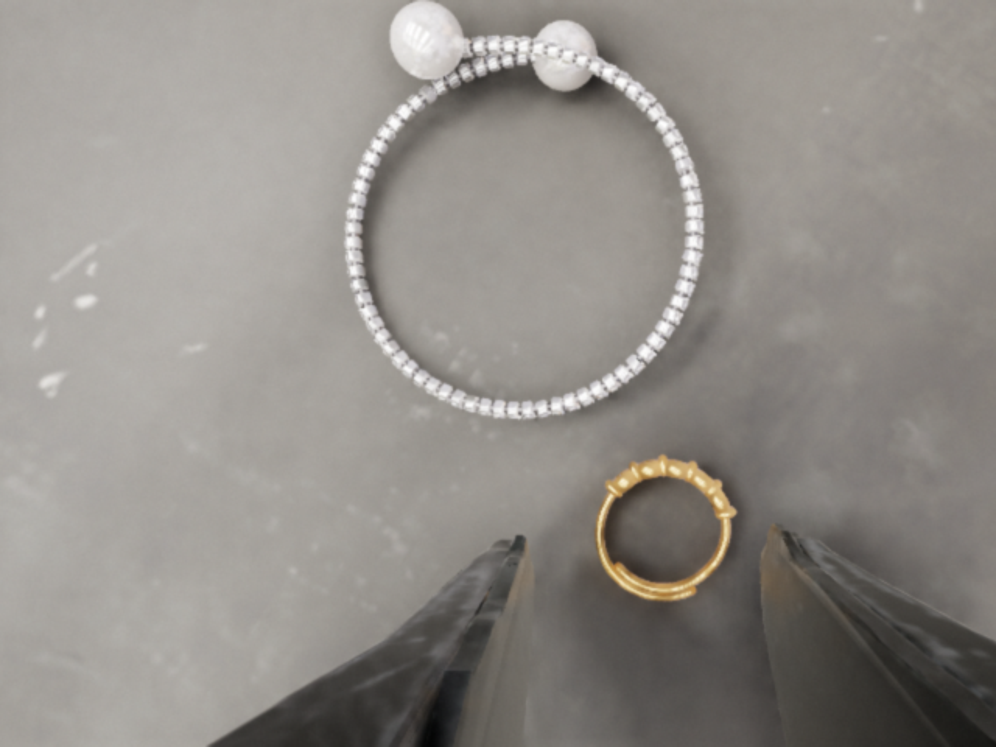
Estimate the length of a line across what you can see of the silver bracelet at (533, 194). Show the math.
Real size: about 6.2 cm
Edges: (480, 413), (575, 23)
Apparent size = sqrt((575 - 480)^2 + (413 - 23)^2) = 401 px
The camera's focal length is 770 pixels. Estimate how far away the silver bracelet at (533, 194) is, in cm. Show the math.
Distance from the camera = focal length * real size / apparent size = 770 * 6.2 / 401 = 11.9 cm
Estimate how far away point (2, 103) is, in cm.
12.8
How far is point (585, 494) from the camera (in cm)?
12.0
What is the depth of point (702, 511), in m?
0.12
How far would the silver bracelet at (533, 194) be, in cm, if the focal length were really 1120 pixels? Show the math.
Distance from the camera = focal length * real size / apparent size = 1120 * 6.2 / 401 = 17.3 cm
